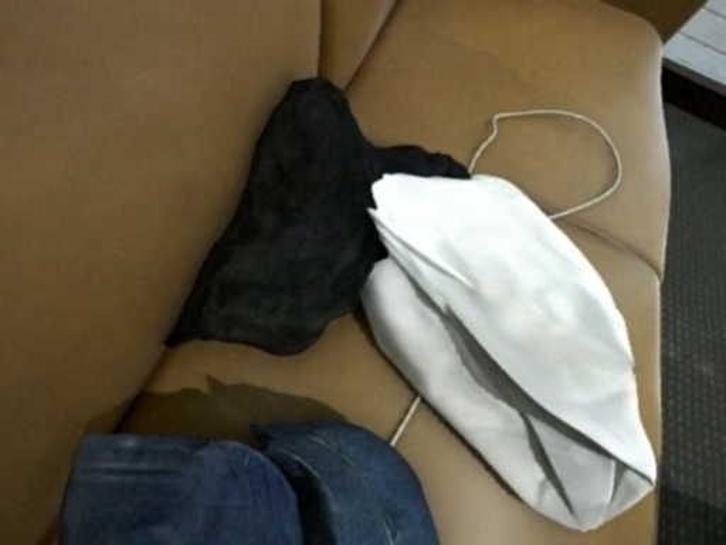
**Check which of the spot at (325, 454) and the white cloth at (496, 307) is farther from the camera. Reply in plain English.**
Between the spot at (325, 454) and the white cloth at (496, 307), the one lying at greater depth is the white cloth at (496, 307).

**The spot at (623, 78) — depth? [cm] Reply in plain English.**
The range from the camera to the spot at (623, 78) is 62.0 cm.

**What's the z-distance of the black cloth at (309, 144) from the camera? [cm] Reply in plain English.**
The estimated depth of the black cloth at (309, 144) from the camera is 27.5 cm.

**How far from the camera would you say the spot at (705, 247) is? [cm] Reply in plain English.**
In camera coordinates, the spot at (705, 247) has a depth of 116.2 cm.

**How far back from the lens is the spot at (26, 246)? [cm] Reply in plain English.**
The depth at the spot at (26, 246) is 15.1 cm.

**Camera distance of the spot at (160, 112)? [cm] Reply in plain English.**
The depth at the spot at (160, 112) is 19.1 cm.

